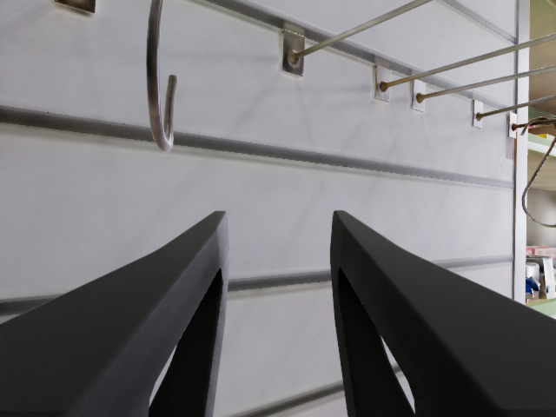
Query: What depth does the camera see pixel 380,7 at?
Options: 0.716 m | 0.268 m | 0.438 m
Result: 0.438 m
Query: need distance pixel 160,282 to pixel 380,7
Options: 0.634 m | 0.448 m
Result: 0.448 m
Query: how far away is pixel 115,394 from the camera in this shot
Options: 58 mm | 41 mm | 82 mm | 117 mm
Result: 41 mm
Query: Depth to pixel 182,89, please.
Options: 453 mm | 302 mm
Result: 302 mm
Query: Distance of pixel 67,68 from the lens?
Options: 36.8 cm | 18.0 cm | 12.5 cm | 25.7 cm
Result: 25.7 cm
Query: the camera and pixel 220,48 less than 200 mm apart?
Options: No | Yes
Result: No
